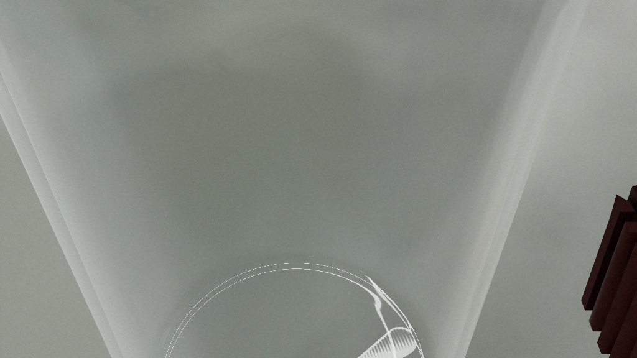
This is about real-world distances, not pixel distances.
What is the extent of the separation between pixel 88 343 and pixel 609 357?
5.39 inches

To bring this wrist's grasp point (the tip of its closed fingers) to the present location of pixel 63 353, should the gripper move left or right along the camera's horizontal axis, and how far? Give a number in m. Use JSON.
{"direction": "left", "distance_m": 0.061}

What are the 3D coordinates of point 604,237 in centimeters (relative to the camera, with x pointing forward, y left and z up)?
(10.1, -4.0, -0.8)

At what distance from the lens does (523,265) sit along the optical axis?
0.676ft

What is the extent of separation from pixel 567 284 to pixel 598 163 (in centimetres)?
5.1

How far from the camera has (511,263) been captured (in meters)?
0.207

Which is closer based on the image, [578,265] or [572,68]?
[578,265]

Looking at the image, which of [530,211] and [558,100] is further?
[558,100]

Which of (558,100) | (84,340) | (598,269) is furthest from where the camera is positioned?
(558,100)

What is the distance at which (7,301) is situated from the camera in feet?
0.647

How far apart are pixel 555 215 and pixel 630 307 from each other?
0.130m

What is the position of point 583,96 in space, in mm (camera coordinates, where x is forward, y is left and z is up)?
(253, -94, 29)

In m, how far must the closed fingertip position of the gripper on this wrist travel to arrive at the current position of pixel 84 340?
0.107

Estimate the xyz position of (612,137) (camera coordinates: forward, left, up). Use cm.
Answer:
(24.0, -9.9, 1.4)

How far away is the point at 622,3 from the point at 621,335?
232 millimetres

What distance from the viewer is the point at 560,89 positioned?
10.07 inches

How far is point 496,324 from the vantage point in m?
0.193

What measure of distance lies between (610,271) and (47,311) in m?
0.152

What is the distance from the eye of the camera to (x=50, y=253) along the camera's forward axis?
0.208 metres

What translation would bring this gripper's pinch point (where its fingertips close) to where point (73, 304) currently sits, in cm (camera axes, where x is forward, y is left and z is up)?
(9.2, 6.2, -2.5)

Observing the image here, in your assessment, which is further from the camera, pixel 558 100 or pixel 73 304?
pixel 558 100

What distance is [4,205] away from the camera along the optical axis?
21.9 centimetres

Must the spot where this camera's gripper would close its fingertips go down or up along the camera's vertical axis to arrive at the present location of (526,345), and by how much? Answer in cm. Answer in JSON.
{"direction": "down", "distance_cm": 3.4}

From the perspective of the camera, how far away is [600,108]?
25.0 centimetres

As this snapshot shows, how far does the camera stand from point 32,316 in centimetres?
19.4

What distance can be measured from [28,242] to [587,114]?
18.7cm

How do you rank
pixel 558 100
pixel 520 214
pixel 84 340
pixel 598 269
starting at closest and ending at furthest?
pixel 598 269 < pixel 84 340 < pixel 520 214 < pixel 558 100
